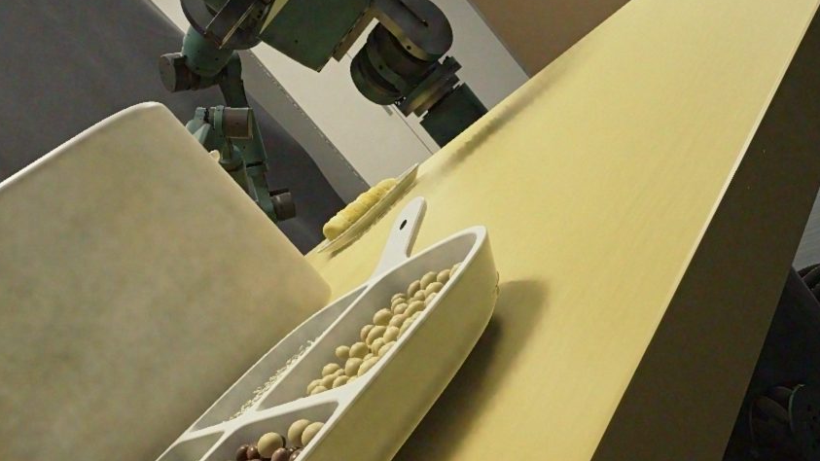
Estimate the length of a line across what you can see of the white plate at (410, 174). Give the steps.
Actual size ≈ 14.8 cm
Edges: (327, 252), (418, 171)
Size in the image = √((418 - 327)² + (252 - 171)²) = 122 px
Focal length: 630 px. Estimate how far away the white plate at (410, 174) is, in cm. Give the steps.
Distance = focal length · actual size / size in the image = 630 · 14.8 / 122 = 76.4 cm
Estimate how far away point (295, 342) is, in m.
0.289
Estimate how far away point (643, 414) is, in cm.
10.5
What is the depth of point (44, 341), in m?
0.289
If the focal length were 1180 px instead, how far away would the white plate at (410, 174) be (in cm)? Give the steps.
Distance = focal length · actual size / size in the image = 1180 · 14.8 / 122 = 143.1 cm
